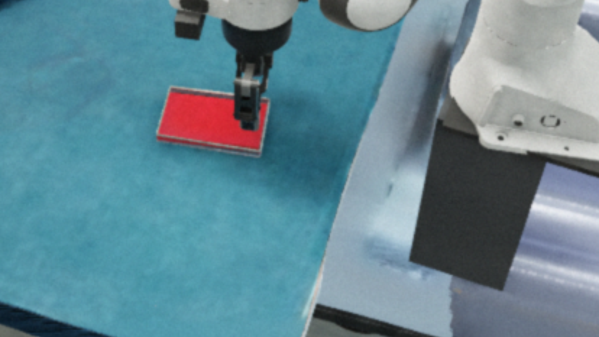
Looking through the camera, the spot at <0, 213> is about 4.4 ft away.
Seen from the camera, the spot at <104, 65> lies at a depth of 4.8 ft.
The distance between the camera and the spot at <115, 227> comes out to 4.4 ft.
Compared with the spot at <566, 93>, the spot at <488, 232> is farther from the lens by 0.8 ft.
